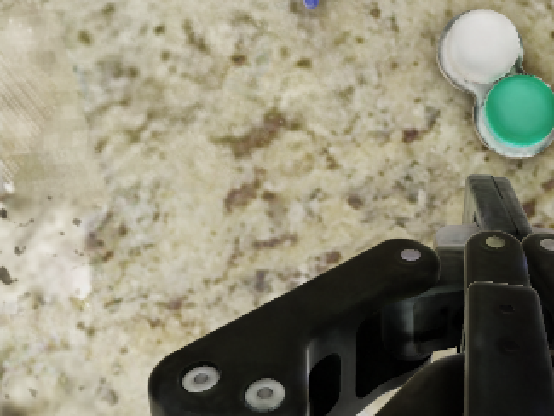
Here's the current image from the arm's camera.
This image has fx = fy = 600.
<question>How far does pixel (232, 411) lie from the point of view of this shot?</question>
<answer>Pixel (232, 411) sits about 8.5 cm away.</answer>
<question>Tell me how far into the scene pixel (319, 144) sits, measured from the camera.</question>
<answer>About 25.6 cm.</answer>
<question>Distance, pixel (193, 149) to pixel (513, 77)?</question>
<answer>roughly 13.8 cm</answer>
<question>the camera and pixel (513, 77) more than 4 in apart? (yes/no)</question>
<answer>yes</answer>
